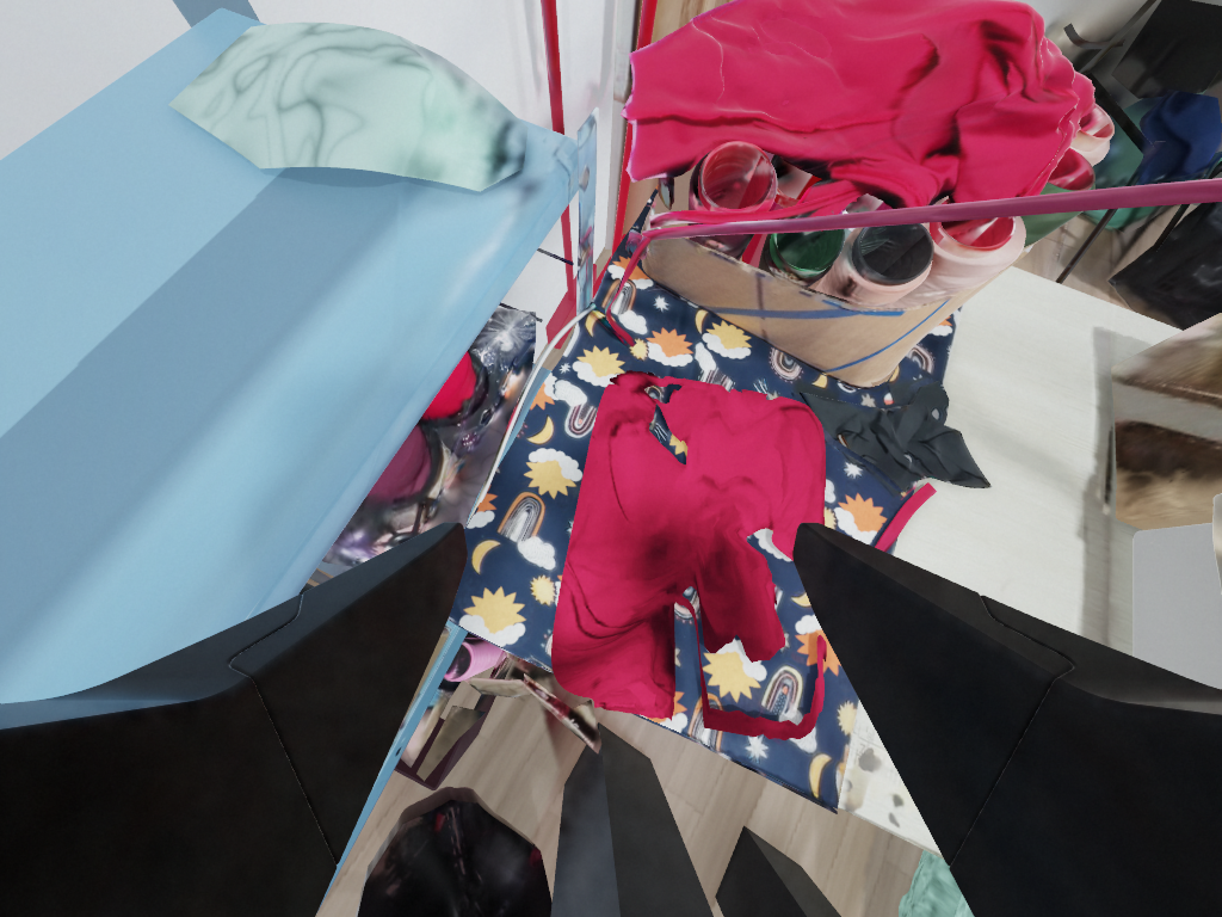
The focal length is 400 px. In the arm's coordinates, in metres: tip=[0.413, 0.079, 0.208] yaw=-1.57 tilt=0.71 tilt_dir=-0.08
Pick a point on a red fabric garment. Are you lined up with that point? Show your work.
Red fabric garment: at (608, 603)
Going straight down, the gripper lands at: (599, 577)
Error right in the image ≈ 0.006 m
Error up in the image ≈ -0.018 m
Image right, in the arm's axes = (cos(yaw), sin(yaw)) = (cos(-1.57), sin(-1.57)) = (0.001, -1.000)
Image up, in the arm's axes = (-sin(yaw), cos(yaw)) = (1.000, 0.001)
Move = error right × image right + error up × image up = 0.006 × (0.001, -1.000) + (-0.018) × (1.000, 0.001) = (-0.018, -0.006) m
New position = tip + move = (0.413, 0.079) + (-0.018, -0.006) = (0.395, 0.073) m
Distance to move = √((-0.018)² + (-0.006)²) = 0.019 m
Lined up (within 0.02 m)? 0.019 < 0.02, so yes
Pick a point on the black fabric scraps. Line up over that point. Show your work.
Black fabric scraps: at (886, 439)
Going straight down, the gripper lands at: (599, 577)
Error right in the image ≈ 0.242 m
Error up in the image ≈ 0.112 m
Image right, in the arm's axes = (cos(yaw), sin(yaw)) = (cos(-1.57), sin(-1.57)) = (0.001, -1.000)
Image up, in the arm's axes = (-sin(yaw), cos(yaw)) = (1.000, 0.001)
Move = error right × image right + error up × image up = 0.242 × (0.001, -1.000) + 0.112 × (1.000, 0.001) = (0.112, -0.242) m
New position = tip + move = (0.413, 0.079) + (0.112, -0.242) = (0.525, -0.163) m
Distance to move = √(0.112² + (-0.242)²) = 0.267 m
Lined up before moving (within 0.02 m)? 0.267 ≥ 0.02, so no
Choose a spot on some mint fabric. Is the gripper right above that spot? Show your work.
Mint fabric: at (402, 122)
Going straight down, the gripper lands at: (599, 577)
Error right in the image ≈ -0.117 m
Error up in the image ≈ 0.236 m
Image right, in the arm's axes = (cos(yaw), sin(yaw)) = (cos(-1.57), sin(-1.57)) = (0.001, -1.000)
Image up, in the arm's axes = (-sin(yaw), cos(yaw)) = (1.000, 0.001)
Move = error right × image right + error up × image up = -0.117 × (0.001, -1.000) + 0.236 × (1.000, 0.001) = (0.236, 0.117) m
New position = tip + move = (0.413, 0.079) + (0.236, 0.117) = (0.649, 0.196) m
Distance to move = √(0.236² + 0.117²) = 0.263 m
Lined up (within 0.02 m)? 0.263 ≥ 0.02, so no
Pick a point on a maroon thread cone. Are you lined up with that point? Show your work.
Maroon thread cone: at (727, 176)
Going straight down, the gripper lands at: (599, 577)
Error right in the image ≈ 0.082 m
Error up in the image ≈ 0.261 m
Image right, in the arm's axes = (cos(yaw), sin(yaw)) = (cos(-1.57), sin(-1.57)) = (0.001, -1.000)
Image up, in the arm's axes = (-sin(yaw), cos(yaw)) = (1.000, 0.001)
Move = error right × image right + error up × image up = 0.082 × (0.001, -1.000) + 0.261 × (1.000, 0.001) = (0.261, -0.082) m
New position = tip + move = (0.413, 0.079) + (0.261, -0.082) = (0.674, -0.003) m
Distance to move = √(0.261² + (-0.082)²) = 0.274 m
Lined up (within 0.02 m)? 0.274 ≥ 0.02, so no
